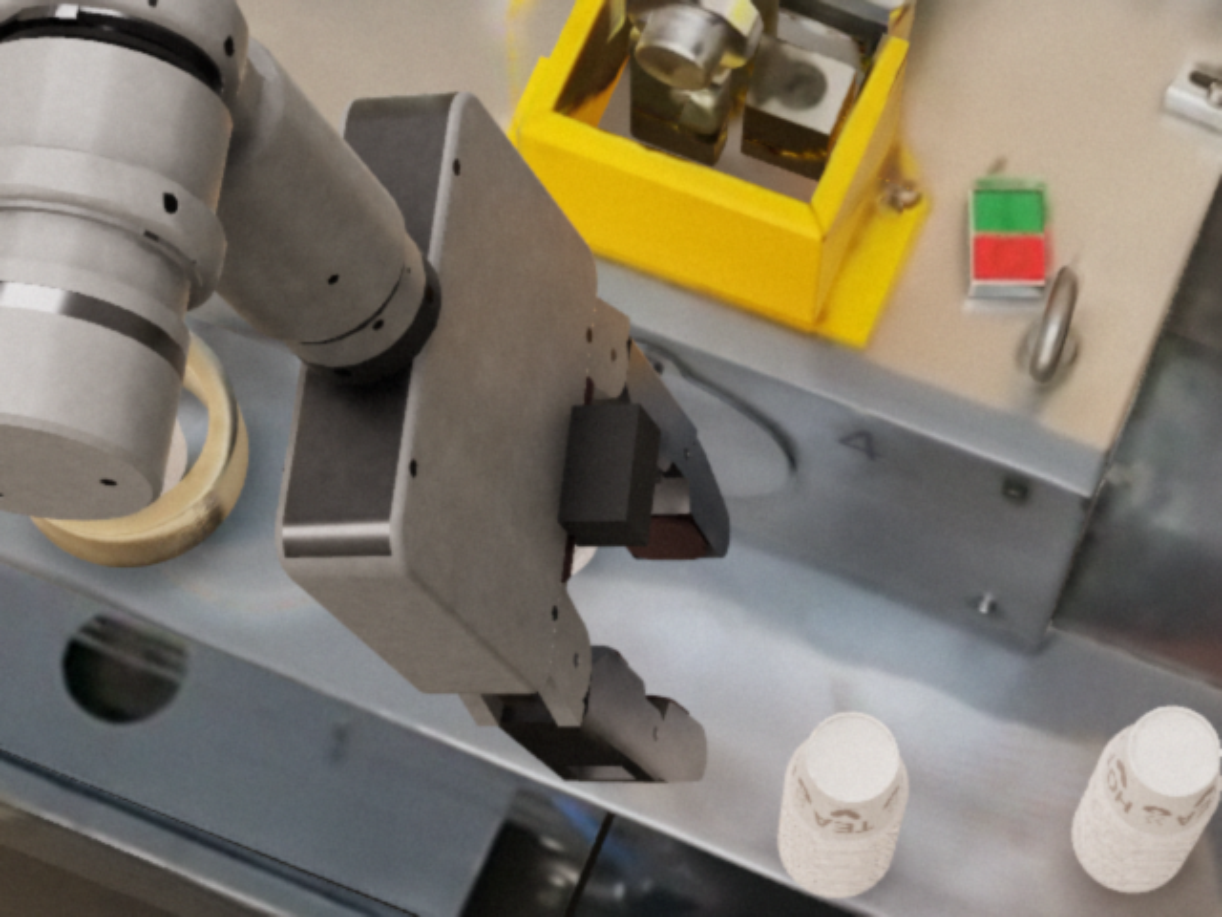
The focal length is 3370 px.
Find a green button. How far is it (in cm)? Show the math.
Pixel: (1012, 213)
Edges: (976, 215), (1038, 211)
Apparent size = √((1038 − 976)² + (215 − 211)²) = 62 px
True size ≈ 2.4 cm
Distance = focal length × true size ÷ apparent size = 3370 × 2.4 ÷ 62 = 130.5 cm
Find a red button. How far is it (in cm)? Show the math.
Pixel: (1012, 256)
Edges: (977, 258), (1040, 255)
Apparent size = √((1040 − 977)² + (258 − 255)²) = 63 px
True size ≈ 2.4 cm
Distance = focal length × true size ÷ apparent size = 3370 × 2.4 ÷ 63 = 128.4 cm
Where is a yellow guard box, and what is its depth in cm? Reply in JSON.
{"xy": [632, 211], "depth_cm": 123.4}
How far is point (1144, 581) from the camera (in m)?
1.416
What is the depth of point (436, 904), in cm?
190.7
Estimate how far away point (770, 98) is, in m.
1.233
